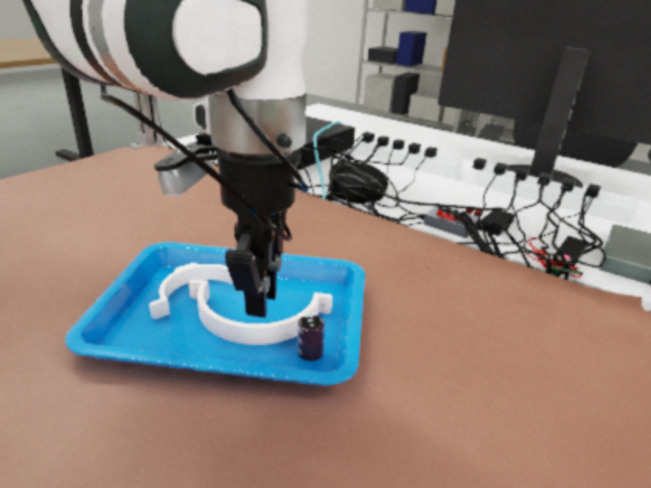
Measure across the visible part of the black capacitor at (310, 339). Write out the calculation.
Physical span ~ 5.3 cm
Edges: (310, 315), (310, 360)
Apparent span = 360 - 315 = 45 px
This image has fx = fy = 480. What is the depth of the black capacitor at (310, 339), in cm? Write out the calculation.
Depth = focal length * physical span / apparent span = 480 * 5.3 / 45 = 56.5 cm
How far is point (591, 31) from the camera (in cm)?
102.6
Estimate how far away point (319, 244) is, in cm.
83.8
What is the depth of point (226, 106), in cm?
40.7
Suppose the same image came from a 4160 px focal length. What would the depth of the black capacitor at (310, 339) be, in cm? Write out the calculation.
Depth = focal length * physical span / apparent span = 4160 * 5.3 / 45 = 490.0 cm
